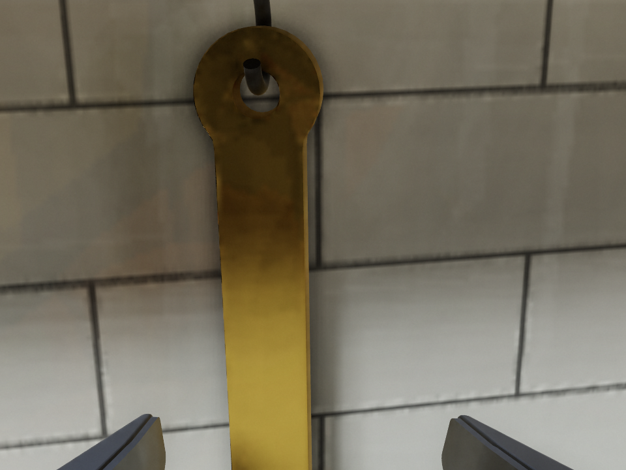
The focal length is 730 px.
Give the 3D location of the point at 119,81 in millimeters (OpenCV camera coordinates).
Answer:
(-38, -30, 143)

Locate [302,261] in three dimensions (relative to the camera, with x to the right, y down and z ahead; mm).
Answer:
(-2, 5, 133)

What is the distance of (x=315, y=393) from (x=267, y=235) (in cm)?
5.4

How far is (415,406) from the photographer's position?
6.97 inches

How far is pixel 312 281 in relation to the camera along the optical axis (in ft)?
0.533

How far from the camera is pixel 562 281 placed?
0.574 feet

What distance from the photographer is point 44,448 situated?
161mm

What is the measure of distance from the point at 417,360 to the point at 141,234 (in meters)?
0.071

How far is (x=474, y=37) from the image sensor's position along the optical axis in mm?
154

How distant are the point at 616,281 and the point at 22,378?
13.9cm

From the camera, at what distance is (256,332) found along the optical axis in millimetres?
137

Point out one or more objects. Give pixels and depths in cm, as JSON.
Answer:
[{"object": "yellow spoon", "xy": [253, 245], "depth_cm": 13.2}]

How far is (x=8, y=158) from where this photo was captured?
0.142 metres

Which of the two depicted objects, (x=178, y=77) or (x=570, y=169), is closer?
(x=178, y=77)

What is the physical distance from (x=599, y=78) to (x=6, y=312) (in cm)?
13.7

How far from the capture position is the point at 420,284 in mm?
168

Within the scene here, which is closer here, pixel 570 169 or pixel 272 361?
pixel 272 361
